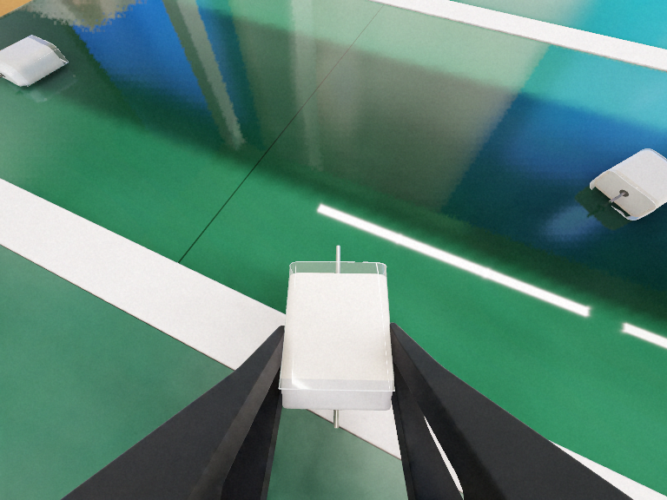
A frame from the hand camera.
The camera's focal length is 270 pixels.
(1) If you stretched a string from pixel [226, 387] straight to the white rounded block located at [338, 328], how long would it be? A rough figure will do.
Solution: 4 centimeters.
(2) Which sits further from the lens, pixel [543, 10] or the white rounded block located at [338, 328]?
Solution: Pixel [543, 10].
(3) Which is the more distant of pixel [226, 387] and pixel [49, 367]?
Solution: Pixel [49, 367].
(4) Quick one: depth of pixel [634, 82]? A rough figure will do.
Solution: 28 centimeters.
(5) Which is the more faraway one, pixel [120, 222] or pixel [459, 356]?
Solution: Pixel [120, 222].
